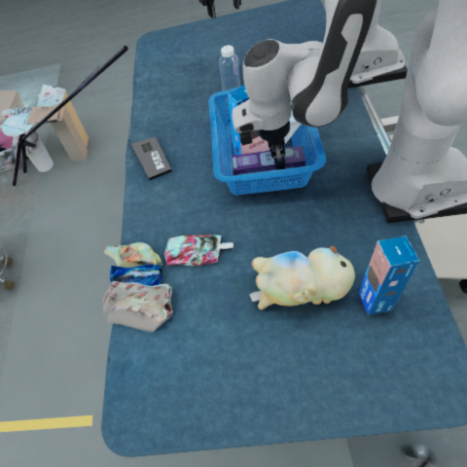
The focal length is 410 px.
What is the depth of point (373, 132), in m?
1.134
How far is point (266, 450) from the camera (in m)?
1.405
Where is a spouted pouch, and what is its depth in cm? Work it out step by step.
Position in the image: (179, 252)
Edges: (164, 252), (219, 249)
Apparent size = √((219 − 164)² + (252 − 249)²) = 55 px
Actual size ≈ 13.8 cm
Depth = focal length × actual size / apparent size = 410 × 13.8 / 55 = 102.9 cm
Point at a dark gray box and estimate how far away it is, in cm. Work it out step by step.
Position in the image: (160, 166)
Edges: (140, 163), (163, 152)
Apparent size = √((163 − 140)² + (163 − 152)²) = 25 px
Actual size ≈ 7.6 cm
Depth = focal length × actual size / apparent size = 410 × 7.6 / 25 = 124.6 cm
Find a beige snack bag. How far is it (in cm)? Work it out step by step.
Position in the image: (125, 307)
Edges: (103, 305), (172, 309)
Apparent size = √((172 − 103)² + (309 − 305)²) = 69 px
Actual size ≈ 16.7 cm
Depth = focal length × actual size / apparent size = 410 × 16.7 / 69 = 99.2 cm
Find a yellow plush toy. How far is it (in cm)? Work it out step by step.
Position in the image: (326, 278)
Edges: (255, 284), (353, 271)
Apparent size = √((353 − 255)² + (284 − 271)²) = 99 px
Actual size ≈ 19.8 cm
Depth = focal length × actual size / apparent size = 410 × 19.8 / 99 = 82.0 cm
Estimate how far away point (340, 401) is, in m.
0.777
